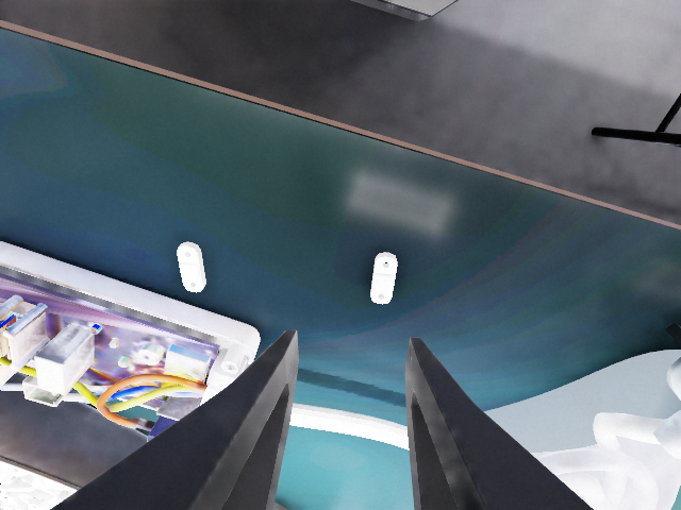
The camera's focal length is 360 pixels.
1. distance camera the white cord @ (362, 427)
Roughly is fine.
15 centimetres.
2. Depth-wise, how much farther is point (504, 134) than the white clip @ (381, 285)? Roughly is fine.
67 centimetres.
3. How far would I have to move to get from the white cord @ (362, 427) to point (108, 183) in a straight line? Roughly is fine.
13 centimetres.
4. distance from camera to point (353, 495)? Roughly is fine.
22 centimetres.
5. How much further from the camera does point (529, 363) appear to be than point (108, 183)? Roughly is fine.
3 centimetres.
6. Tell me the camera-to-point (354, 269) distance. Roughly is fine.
13 centimetres.
